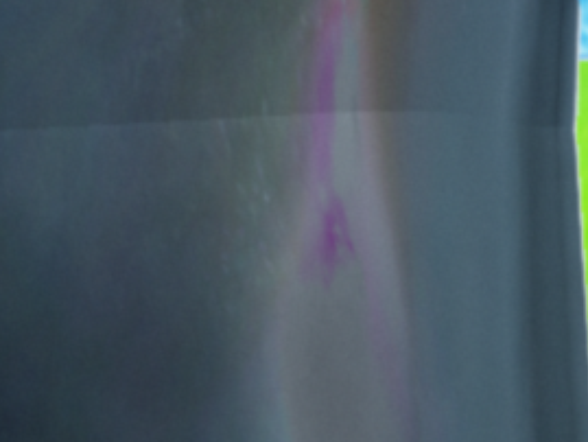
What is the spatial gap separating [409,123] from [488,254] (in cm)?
2.2

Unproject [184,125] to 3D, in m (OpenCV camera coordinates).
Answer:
(-0.015, -0.013, 0.191)

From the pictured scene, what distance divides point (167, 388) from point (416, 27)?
0.063 metres

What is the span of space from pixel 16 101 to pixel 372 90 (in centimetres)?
5.7

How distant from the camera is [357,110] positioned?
0.593ft

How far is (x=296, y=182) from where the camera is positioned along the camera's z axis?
0.184 metres

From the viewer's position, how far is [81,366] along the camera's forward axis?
0.204 meters

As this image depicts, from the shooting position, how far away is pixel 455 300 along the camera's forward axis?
0.182m

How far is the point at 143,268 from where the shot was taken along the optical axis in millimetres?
196

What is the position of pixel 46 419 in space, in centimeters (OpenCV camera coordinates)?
(-3.8, 3.0, 20.9)

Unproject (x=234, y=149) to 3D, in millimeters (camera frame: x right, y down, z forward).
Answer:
(-8, -10, 188)

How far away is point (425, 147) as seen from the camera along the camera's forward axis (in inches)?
7.09

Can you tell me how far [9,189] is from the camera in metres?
0.203

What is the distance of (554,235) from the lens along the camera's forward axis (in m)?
0.196

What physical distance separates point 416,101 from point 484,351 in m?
0.035

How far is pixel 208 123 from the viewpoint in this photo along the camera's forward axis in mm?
189
